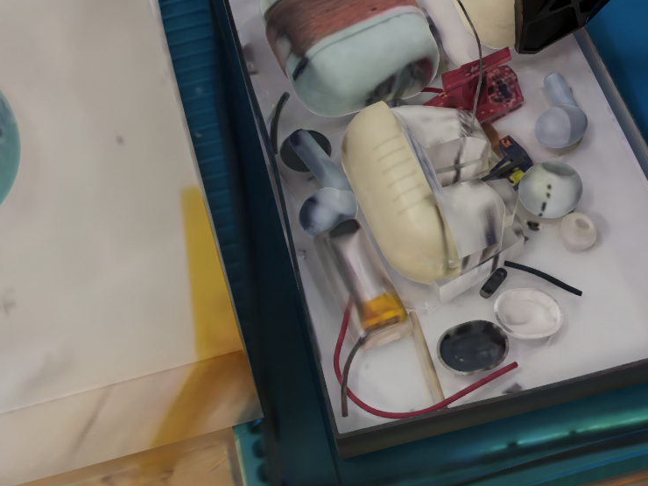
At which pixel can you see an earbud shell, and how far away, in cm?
[535,192], 31.9 cm

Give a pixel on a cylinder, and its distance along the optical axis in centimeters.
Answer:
(346,275), 31.1 centimeters

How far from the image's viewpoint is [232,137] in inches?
13.76

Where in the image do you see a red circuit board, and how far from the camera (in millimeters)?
(485, 89), 338 millimeters

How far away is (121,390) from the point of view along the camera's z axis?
0.272 meters

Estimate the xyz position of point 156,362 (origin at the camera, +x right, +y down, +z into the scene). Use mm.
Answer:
(-37, 27, 269)

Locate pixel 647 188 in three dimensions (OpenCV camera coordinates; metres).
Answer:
(0.088, -0.015, 0.327)

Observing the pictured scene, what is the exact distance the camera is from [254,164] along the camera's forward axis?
0.343 m

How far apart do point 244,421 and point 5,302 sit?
6.7 cm

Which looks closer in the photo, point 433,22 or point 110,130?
point 110,130

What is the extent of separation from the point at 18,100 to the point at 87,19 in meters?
0.023

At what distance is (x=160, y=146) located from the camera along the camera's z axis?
0.869 ft

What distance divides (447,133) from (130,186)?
98mm

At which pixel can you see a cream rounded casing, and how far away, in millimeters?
(405, 201), 307 millimeters

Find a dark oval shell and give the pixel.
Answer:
(485, 343)

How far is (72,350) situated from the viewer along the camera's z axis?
0.267 metres

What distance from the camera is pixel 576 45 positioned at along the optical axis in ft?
1.179

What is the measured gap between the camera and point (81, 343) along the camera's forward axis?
26.7cm

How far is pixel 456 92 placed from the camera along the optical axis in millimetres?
346

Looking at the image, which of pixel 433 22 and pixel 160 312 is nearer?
pixel 160 312

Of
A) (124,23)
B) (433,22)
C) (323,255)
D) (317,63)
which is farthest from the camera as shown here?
(433,22)

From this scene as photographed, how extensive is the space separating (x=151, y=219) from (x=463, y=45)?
138mm
